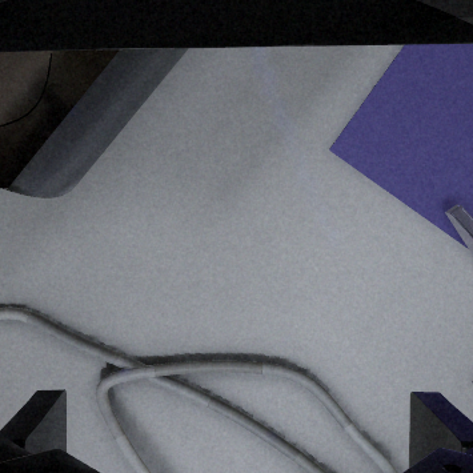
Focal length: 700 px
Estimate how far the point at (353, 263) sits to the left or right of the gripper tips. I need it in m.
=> Right by 0.082 m.
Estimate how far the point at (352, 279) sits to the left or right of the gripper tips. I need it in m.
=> Right by 0.081 m.
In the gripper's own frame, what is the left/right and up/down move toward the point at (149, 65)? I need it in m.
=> Left by 0.044 m, then up by 0.135 m.
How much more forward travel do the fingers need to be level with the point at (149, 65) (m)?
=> 0.253 m.
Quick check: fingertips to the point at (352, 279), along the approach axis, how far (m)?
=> 0.245 m.
